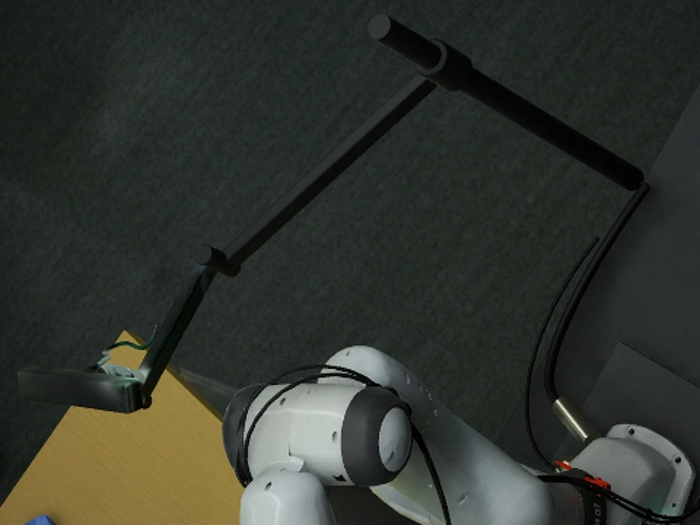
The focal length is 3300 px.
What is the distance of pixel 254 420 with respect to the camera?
356.0 centimetres

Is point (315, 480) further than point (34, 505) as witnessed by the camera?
No

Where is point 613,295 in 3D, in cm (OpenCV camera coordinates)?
(33.9, 4.2, 425.2)

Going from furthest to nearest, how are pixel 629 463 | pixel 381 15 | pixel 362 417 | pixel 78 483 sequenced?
1. pixel 78 483
2. pixel 629 463
3. pixel 381 15
4. pixel 362 417

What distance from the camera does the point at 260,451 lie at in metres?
3.574

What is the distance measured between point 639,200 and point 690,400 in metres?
0.276

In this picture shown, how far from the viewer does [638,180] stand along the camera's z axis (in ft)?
13.985

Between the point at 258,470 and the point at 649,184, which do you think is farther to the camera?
the point at 649,184

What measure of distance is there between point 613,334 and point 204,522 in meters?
0.596

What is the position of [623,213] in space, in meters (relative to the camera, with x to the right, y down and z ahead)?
(0.351, -0.063, 4.233)

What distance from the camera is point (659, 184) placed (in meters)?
4.259

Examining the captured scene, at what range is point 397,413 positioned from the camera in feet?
11.624

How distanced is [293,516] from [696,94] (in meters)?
1.037

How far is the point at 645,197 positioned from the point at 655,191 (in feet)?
0.052

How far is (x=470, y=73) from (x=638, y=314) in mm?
479

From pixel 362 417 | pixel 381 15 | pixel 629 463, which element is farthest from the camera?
pixel 629 463

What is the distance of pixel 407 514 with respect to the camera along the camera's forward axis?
3.879 meters

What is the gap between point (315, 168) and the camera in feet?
12.987

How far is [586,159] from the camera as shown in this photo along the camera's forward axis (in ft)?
13.684

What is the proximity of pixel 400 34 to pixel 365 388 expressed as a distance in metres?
0.472

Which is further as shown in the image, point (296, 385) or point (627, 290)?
point (627, 290)

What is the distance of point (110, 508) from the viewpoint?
444.5 cm

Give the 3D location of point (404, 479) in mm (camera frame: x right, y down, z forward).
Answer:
(62, 245, 3734)
